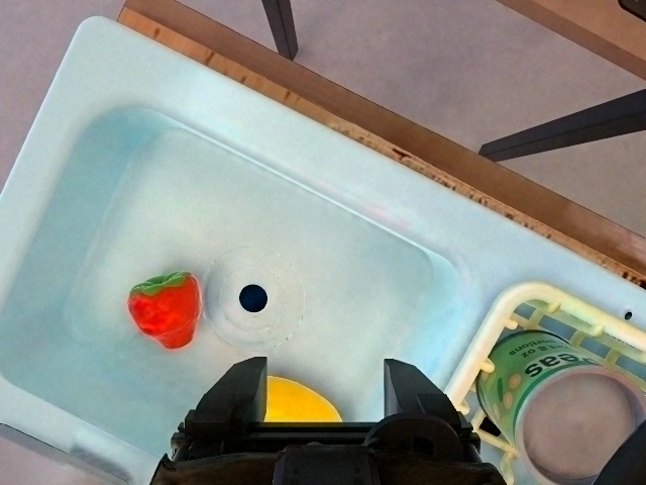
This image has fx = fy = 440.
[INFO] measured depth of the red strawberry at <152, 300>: 23.4 centimeters
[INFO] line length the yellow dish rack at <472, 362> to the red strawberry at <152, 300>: 16.8 centimeters
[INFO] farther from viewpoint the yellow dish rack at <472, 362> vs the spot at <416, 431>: the yellow dish rack at <472, 362>
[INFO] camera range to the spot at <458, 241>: 21.3 centimeters
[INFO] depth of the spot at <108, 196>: 26.1 centimeters
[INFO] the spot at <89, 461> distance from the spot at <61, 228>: 12.2 centimeters
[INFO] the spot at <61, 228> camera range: 23.4 centimeters
